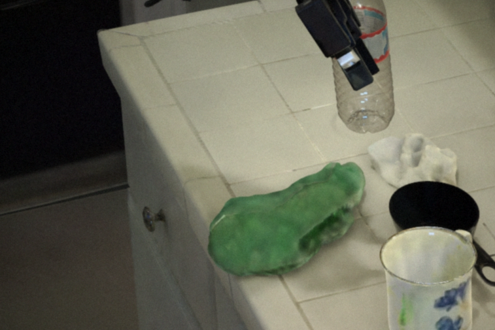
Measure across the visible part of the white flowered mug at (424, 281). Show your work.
Actual size ≈ 7.8 cm
Opposite edges: (386, 281), (471, 281)
Size in the image = 471 - 386 = 85 px
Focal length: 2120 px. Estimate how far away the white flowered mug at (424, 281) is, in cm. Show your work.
Depth = focal length * actual size / size in the image = 2120 * 7.8 / 85 = 194.5 cm
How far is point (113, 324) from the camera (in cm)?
353.9
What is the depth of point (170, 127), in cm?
232.9
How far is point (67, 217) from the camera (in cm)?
380.7
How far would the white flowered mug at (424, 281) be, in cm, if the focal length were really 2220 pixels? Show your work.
Depth = focal length * actual size / size in the image = 2220 * 7.8 / 85 = 203.7 cm
